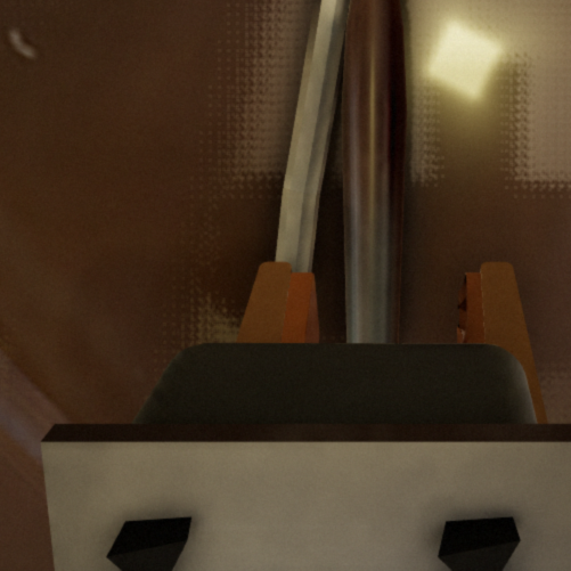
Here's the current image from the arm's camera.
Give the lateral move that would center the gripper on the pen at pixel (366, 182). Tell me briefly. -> About 0.004 metres to the left, I think.
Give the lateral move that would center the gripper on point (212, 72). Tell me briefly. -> About 0.031 metres to the left, I think.
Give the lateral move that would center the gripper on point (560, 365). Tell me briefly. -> About 0.029 metres to the right, I think.
